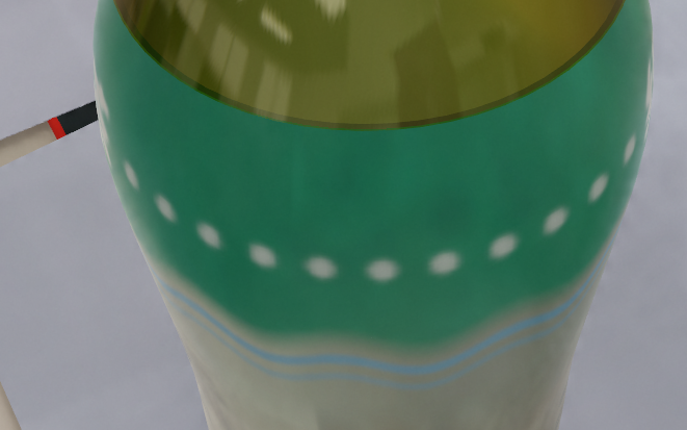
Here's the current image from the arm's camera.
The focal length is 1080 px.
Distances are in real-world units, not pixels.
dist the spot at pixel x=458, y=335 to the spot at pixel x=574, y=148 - 2.3 cm
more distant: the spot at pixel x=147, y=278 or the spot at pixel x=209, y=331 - the spot at pixel x=147, y=278
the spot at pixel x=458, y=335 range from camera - 10.7 cm
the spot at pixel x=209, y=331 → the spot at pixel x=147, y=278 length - 17.7 cm
